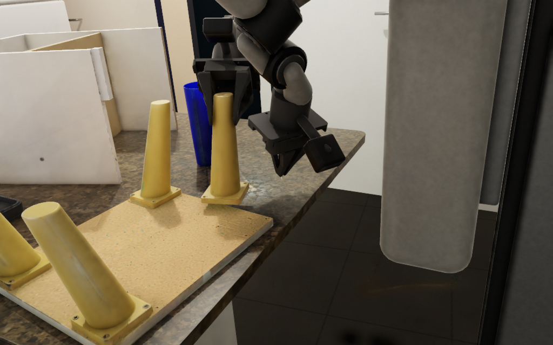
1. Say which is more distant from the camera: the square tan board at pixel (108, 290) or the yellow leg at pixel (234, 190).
The yellow leg
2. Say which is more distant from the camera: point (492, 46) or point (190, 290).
Point (190, 290)
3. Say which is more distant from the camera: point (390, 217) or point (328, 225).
Point (328, 225)
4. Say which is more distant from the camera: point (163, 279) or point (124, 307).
Point (163, 279)
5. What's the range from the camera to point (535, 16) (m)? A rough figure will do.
0.37 m
